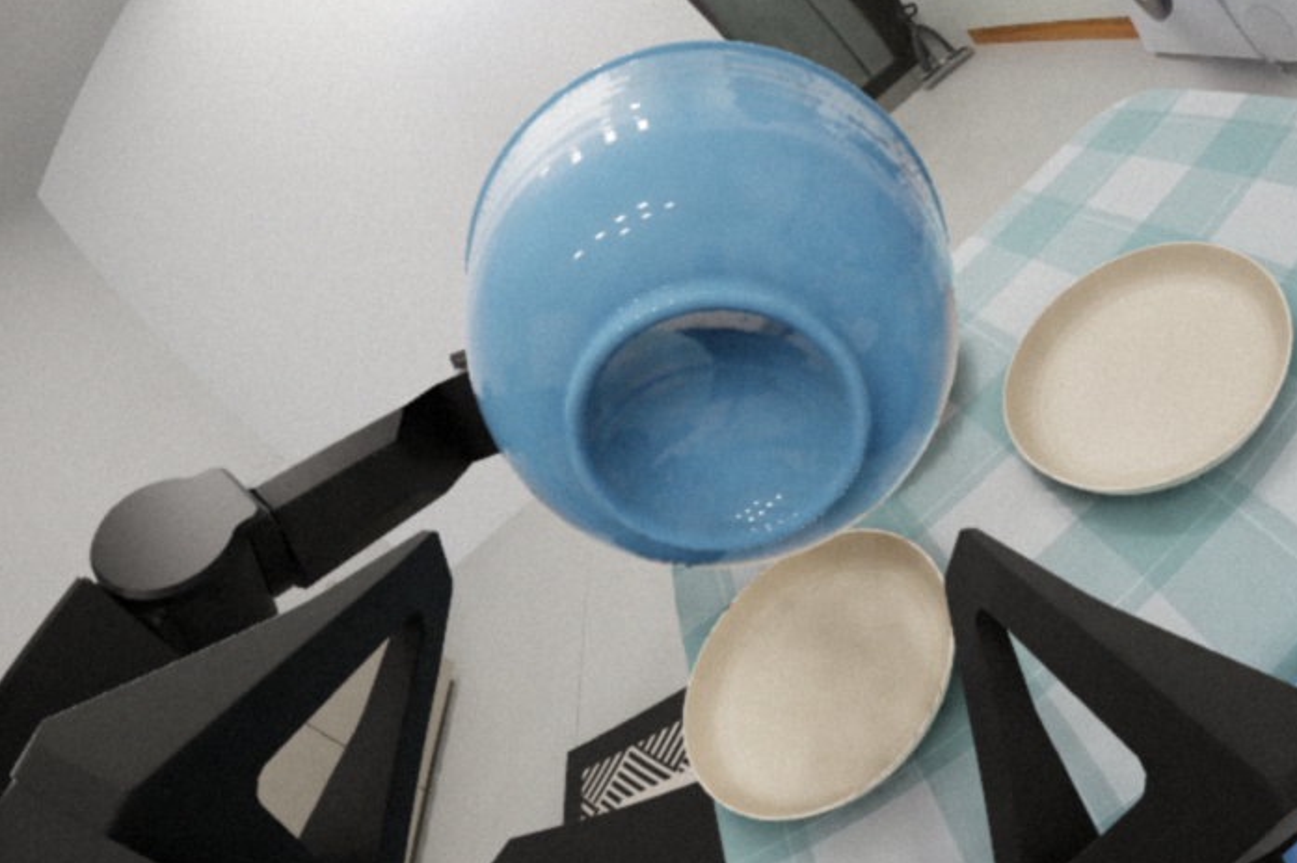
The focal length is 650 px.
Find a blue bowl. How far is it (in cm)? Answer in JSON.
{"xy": [797, 318], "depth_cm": 12.8}
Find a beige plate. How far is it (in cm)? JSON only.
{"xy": [795, 730], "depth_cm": 35.7}
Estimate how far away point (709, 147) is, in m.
0.134
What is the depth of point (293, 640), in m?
0.064
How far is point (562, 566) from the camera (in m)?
1.824
